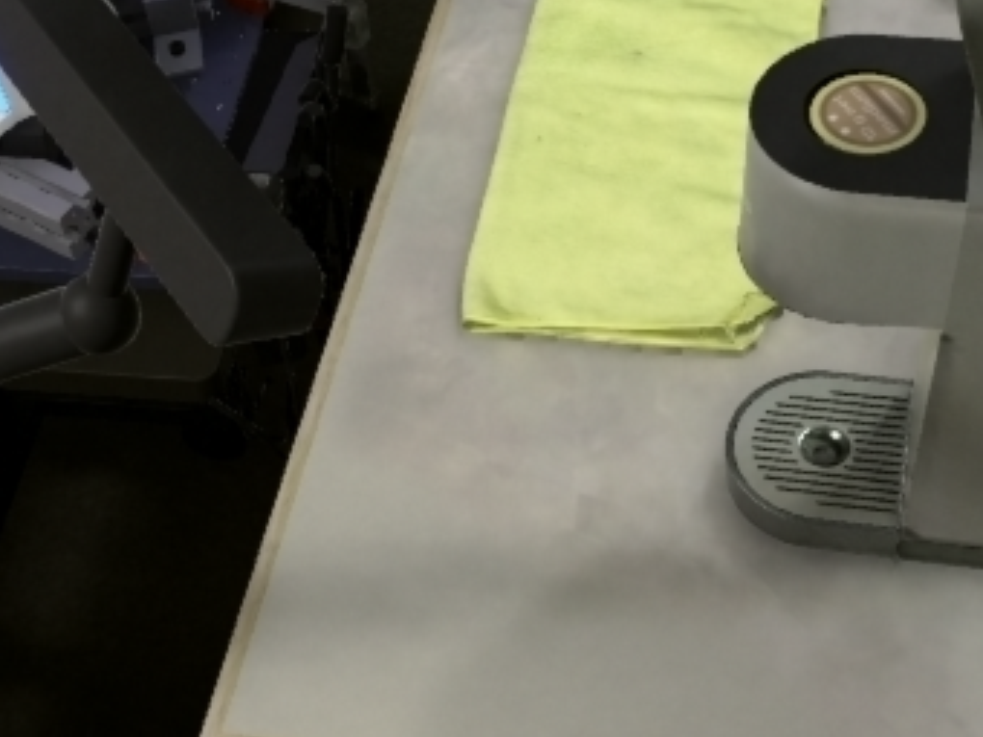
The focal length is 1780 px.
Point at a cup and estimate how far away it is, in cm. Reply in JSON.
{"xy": [848, 105], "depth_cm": 79.3}
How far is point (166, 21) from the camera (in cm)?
129.5
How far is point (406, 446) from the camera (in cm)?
106.1
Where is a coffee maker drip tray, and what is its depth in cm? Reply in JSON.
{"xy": [805, 426], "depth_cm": 100.4}
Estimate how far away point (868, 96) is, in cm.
79.5
